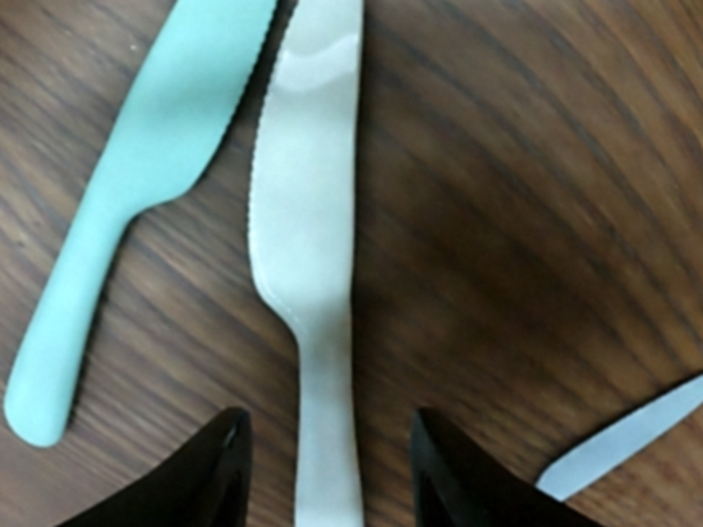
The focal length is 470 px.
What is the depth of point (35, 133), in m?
0.09
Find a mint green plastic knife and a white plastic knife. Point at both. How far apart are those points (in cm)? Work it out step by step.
Mint green plastic knife: pixel (234, 17), depth ≈ 8.1 cm
White plastic knife: pixel (311, 104), depth ≈ 8.8 cm
Offset across the image ≈ 2.2 cm
Depth offset = 8.8 - 8.1 = 0.7 cm
Straight-line distance = sqrt(offset across the image^2 + depth offset^2) = sqrt(2.2^2 + 0.7^2) = 2.3 cm
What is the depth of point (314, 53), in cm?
8.5
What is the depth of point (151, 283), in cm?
10.7
